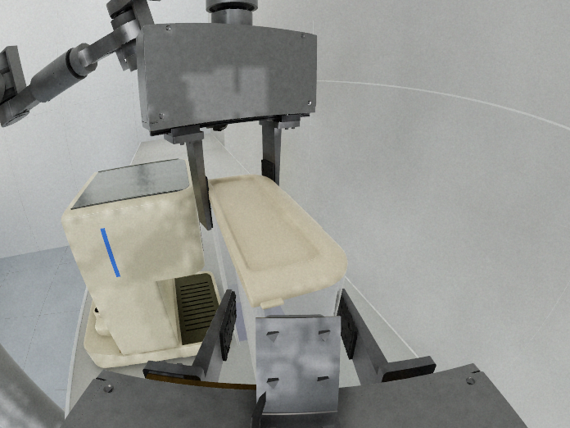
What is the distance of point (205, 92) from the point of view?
199mm

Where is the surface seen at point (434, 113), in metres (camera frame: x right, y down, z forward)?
(0.205, -0.138, 0.326)

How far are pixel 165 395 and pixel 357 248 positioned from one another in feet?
1.69

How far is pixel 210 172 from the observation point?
1.26 meters

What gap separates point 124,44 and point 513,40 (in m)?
0.56

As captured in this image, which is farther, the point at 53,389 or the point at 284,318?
the point at 53,389

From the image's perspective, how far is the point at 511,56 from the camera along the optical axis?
0.20m

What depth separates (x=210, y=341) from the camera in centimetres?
13.1

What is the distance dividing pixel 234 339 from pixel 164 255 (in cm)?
22.2

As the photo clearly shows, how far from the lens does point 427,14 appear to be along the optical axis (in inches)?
11.03

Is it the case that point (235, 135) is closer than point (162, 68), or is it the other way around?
point (162, 68)

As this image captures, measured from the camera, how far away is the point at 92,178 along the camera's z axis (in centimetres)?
36.1

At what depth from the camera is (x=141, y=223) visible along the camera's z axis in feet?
0.96

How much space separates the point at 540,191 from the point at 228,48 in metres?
0.33

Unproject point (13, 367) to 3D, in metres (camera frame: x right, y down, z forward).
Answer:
(-0.549, 0.308, 0.304)

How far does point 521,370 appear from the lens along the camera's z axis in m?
0.22

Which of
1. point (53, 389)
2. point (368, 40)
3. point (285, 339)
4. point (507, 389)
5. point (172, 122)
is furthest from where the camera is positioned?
point (53, 389)
